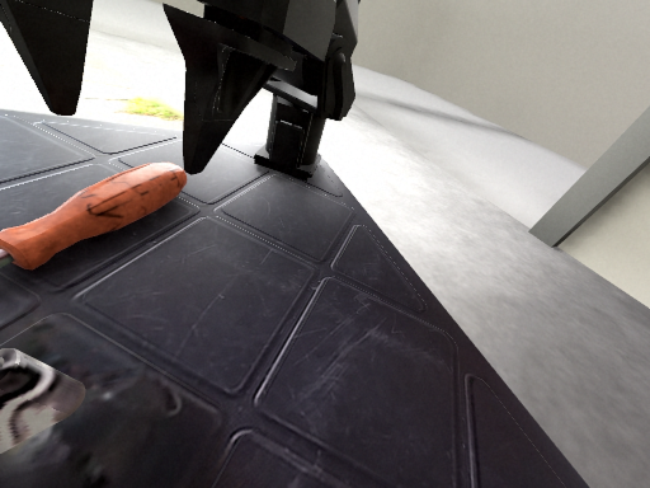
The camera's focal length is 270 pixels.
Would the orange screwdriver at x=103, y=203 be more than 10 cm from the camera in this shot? yes
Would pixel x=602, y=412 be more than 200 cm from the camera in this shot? no
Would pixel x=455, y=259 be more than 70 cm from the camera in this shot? yes
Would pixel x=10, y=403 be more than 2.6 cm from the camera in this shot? yes
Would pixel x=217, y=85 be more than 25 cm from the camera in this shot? no
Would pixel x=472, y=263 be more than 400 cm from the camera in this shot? no
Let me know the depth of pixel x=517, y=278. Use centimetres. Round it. 157 cm
